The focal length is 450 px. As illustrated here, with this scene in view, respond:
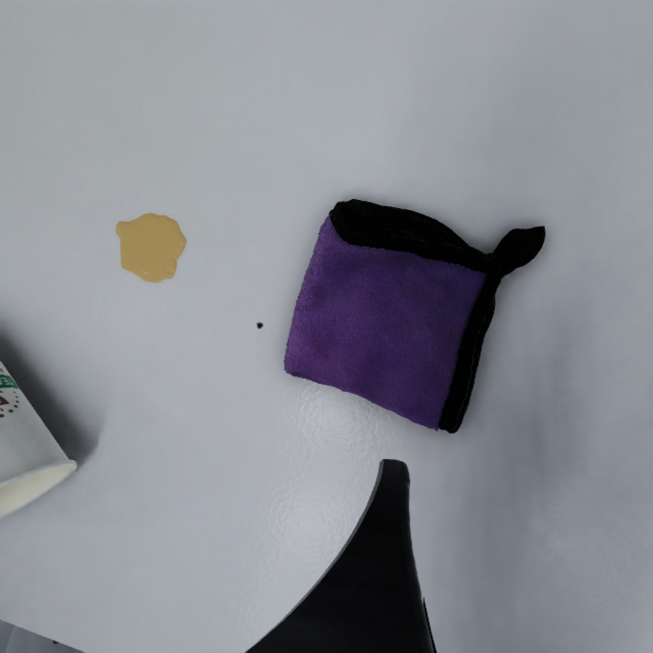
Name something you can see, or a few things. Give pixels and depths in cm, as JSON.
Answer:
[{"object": "purple rag", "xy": [388, 298], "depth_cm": 26.2}]

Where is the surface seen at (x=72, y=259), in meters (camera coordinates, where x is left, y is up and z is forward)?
(0.166, 0.044, 0.298)

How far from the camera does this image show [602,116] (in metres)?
0.270

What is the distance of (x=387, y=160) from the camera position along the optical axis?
0.280 metres

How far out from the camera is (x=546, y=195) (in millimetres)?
273

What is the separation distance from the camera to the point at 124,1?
0.965ft

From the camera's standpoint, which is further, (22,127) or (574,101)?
(22,127)

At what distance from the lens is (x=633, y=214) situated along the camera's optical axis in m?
0.269

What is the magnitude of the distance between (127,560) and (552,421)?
282mm

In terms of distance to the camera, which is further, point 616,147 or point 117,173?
point 117,173

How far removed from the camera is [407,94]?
27.9 centimetres

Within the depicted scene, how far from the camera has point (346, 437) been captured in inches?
11.14

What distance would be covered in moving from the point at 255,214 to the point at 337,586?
0.253 metres

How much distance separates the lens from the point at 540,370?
273mm

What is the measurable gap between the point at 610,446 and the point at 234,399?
0.753ft

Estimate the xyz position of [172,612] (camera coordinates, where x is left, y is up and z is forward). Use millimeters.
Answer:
(99, -184, 293)

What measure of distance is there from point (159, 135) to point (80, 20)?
0.093 meters
